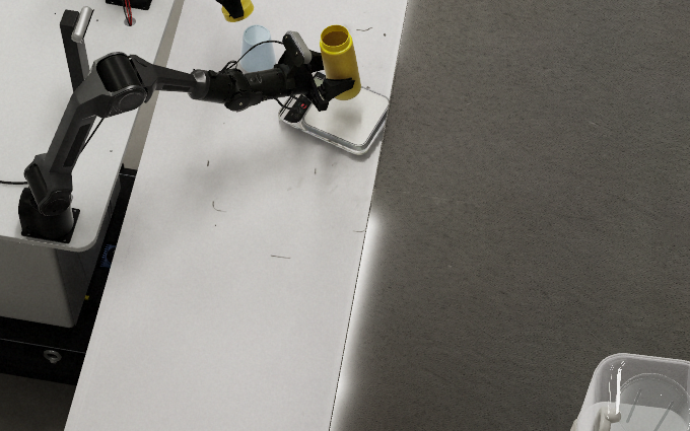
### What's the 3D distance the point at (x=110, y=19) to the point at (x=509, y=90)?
0.86 m

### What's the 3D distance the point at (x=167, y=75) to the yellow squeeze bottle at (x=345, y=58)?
0.35 m

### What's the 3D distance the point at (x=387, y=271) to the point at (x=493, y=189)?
0.28 m

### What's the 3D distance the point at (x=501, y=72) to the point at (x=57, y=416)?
1.32 m

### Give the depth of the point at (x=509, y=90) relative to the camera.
3.16 m

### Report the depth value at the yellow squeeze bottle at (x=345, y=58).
3.02 m

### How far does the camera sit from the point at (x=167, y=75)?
2.87 m

